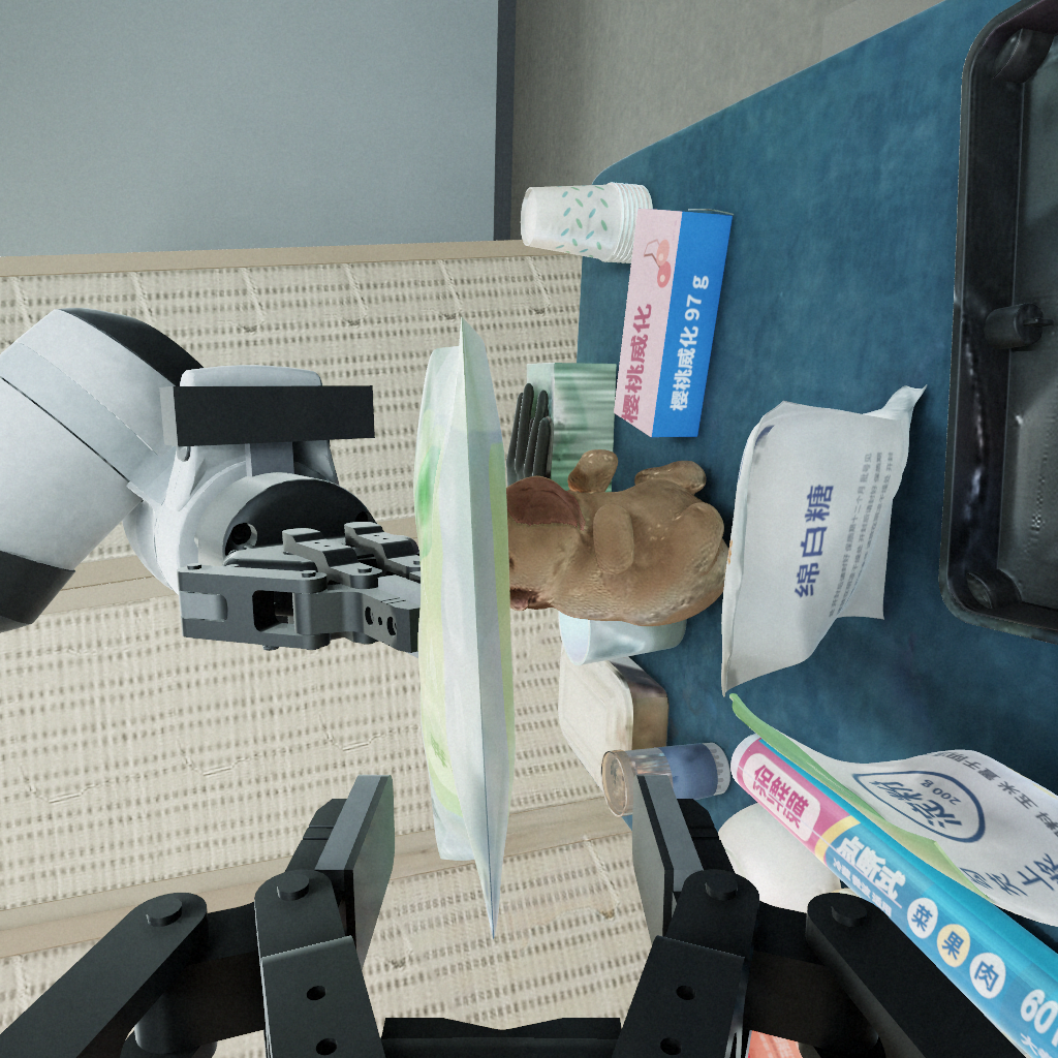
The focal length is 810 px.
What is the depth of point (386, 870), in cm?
16.9
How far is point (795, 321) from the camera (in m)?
0.57
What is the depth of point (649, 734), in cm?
76.9
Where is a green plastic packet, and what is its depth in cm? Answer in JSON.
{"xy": [476, 522], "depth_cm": 17.8}
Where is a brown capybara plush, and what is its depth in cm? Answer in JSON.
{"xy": [625, 556], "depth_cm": 59.8}
